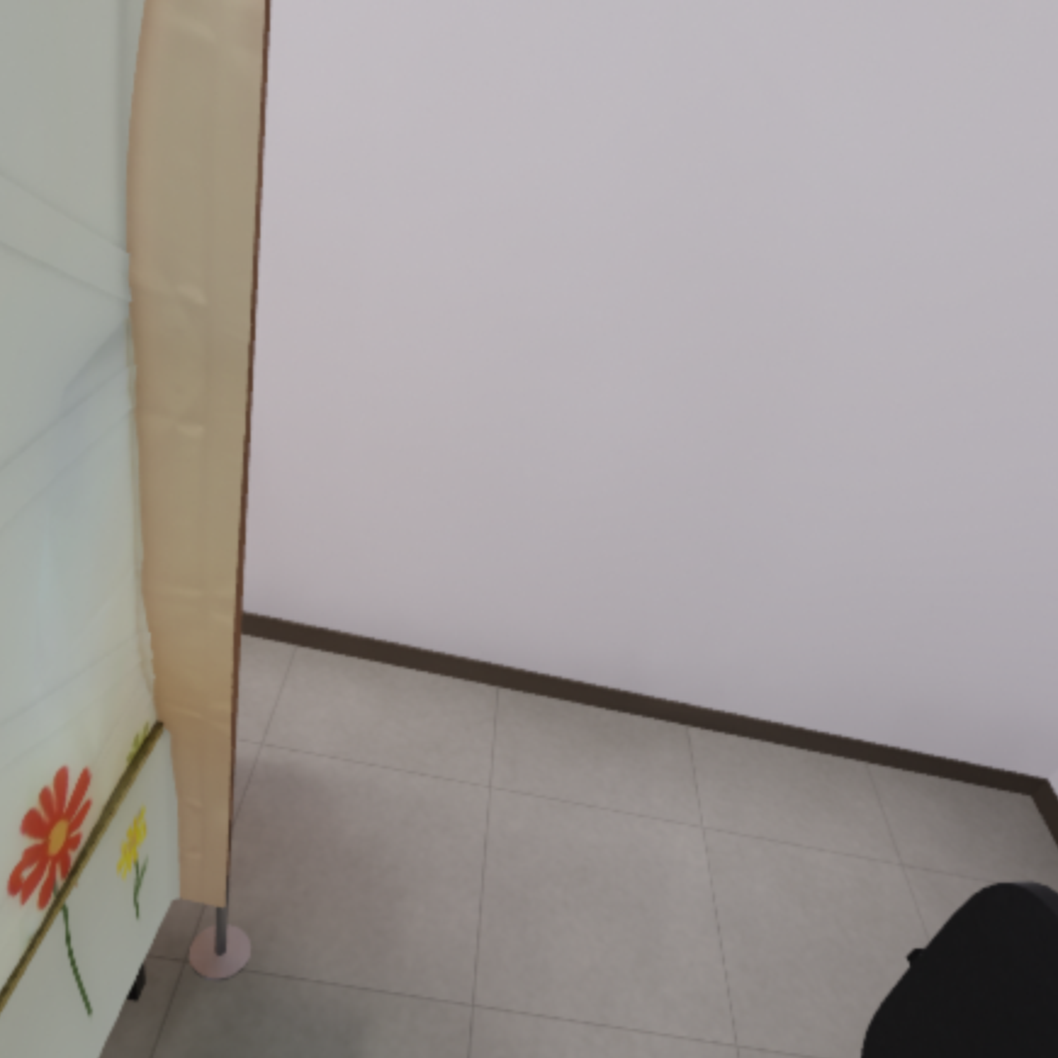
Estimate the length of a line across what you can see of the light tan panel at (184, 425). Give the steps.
True span ≈ 12.1 cm
Opposite edges: (136, 423), (245, 428)
Apparent span = sqrt((245 - 136)^2 + (428 - 423)^2) = 109 px
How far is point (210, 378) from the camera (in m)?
0.906
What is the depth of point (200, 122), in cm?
75.7
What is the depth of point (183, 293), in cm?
85.2
